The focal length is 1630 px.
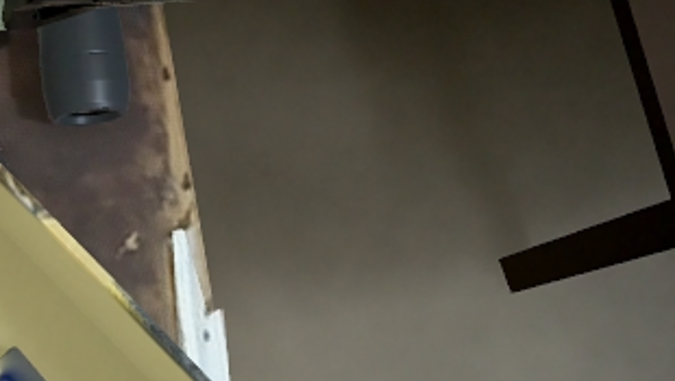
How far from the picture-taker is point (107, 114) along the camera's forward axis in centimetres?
71.4

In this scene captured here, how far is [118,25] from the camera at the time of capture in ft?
2.308

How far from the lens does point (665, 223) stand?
1.191 meters

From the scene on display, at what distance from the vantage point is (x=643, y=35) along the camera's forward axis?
1.109 meters

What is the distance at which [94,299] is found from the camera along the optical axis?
0.648 m

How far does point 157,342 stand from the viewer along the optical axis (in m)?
0.610
